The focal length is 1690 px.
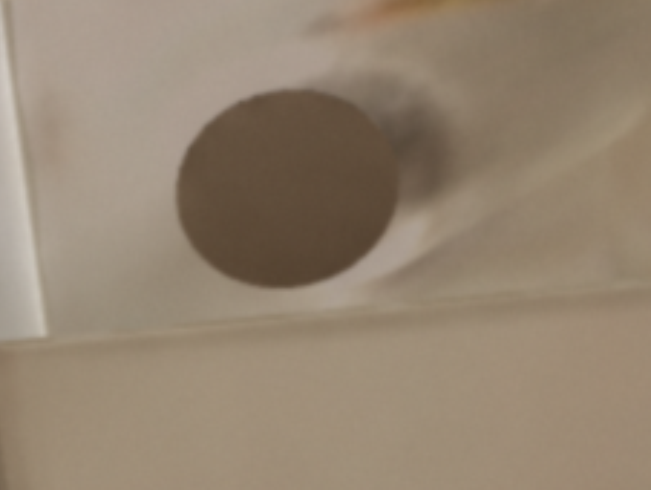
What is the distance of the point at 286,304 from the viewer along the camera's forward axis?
333 mm

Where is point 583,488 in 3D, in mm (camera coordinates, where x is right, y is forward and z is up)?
(32, 211, -30)

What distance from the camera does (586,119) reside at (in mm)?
322

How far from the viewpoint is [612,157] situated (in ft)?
1.072

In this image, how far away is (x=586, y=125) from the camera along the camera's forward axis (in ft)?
1.058

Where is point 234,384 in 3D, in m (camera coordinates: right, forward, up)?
(-0.011, 0.196, -0.016)

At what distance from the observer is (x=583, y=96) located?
1.047ft

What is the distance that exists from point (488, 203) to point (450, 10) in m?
0.041

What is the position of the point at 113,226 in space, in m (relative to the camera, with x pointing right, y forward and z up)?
(-0.040, 0.319, 0.004)

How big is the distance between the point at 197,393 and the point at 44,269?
130 mm

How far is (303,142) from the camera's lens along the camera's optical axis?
0.315 meters

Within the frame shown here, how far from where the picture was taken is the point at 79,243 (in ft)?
1.050

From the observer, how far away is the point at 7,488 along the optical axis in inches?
7.91

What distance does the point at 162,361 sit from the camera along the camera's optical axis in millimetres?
193
